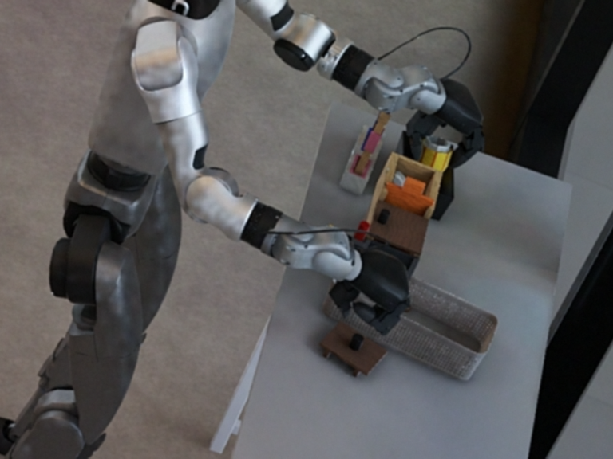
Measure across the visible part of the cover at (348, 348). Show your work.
True size: about 8.0 cm
Opposite edges: (327, 335), (375, 366)
Size in the image = sqrt((375 - 327)^2 + (366 - 335)^2) = 57 px
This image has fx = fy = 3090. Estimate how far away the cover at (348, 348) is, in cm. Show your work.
Depth = focal length * true size / size in the image = 3090 * 8.0 / 57 = 433.7 cm
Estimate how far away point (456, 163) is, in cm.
458.5
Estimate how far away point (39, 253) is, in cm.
539.5
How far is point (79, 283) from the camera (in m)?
4.404
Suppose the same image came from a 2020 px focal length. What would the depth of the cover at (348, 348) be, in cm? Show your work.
Depth = focal length * true size / size in the image = 2020 * 8.0 / 57 = 283.5 cm
